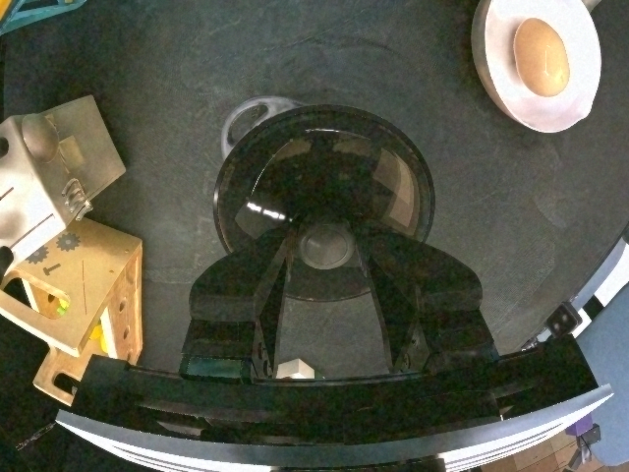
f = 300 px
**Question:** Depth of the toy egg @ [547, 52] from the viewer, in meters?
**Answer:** Depth: 0.118 m.

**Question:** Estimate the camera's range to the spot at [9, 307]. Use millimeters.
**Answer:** Estimated at 127 mm.

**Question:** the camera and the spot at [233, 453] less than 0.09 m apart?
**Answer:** yes

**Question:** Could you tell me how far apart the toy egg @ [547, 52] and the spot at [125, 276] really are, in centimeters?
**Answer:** I get 36.2 cm.

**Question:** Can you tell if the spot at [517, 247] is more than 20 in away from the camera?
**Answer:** no

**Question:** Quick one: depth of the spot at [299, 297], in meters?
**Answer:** Approximately 0.177 m.

